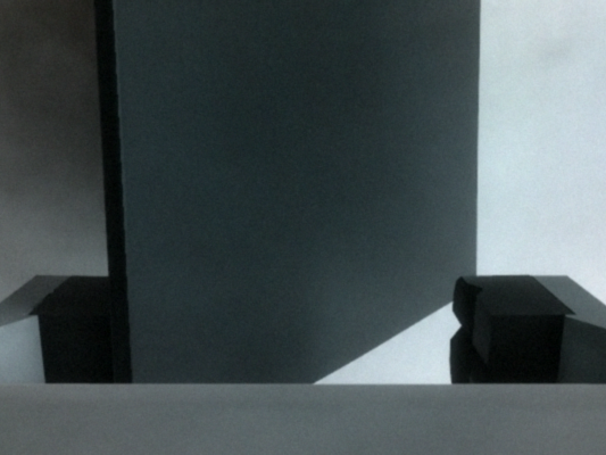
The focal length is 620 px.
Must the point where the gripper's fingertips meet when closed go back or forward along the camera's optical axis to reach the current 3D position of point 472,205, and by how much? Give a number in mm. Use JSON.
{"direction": "forward", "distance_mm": 69}

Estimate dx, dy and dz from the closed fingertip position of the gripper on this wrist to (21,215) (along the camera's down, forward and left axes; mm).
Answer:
(-16, 44, 62)

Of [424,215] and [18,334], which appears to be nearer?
[18,334]

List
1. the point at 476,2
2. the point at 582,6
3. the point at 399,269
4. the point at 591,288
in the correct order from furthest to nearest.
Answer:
the point at 591,288 > the point at 582,6 > the point at 476,2 > the point at 399,269

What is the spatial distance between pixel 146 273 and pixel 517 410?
0.05 m

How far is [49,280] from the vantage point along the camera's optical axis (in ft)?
0.27

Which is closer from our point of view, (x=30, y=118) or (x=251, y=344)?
(x=251, y=344)

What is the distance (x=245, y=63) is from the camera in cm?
8.1

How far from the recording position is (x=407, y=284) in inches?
5.04

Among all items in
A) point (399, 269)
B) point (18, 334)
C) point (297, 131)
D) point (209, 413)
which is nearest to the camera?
point (209, 413)

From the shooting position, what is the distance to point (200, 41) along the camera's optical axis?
0.07 meters

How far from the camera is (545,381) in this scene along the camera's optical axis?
2.85 inches

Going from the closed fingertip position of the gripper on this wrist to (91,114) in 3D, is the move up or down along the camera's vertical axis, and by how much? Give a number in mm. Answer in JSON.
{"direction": "up", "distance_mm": 40}

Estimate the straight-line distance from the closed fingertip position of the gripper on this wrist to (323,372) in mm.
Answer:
16

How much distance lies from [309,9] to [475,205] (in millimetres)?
86

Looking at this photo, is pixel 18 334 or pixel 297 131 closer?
pixel 18 334

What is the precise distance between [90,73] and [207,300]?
0.09 meters

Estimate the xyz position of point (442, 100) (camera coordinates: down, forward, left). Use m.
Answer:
(-0.029, 0.139, -0.032)

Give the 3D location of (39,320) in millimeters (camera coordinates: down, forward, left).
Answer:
(11, 70, 30)

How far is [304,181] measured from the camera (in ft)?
0.31

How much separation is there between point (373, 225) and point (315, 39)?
0.04 metres

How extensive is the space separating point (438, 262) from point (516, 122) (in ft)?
0.37

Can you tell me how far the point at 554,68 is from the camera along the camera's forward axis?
0.24 meters

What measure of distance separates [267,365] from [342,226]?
0.092 feet

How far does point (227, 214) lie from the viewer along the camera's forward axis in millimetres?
80

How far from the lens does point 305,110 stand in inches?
3.69

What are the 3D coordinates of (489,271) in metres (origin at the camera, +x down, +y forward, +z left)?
(0.016, 0.230, -0.070)
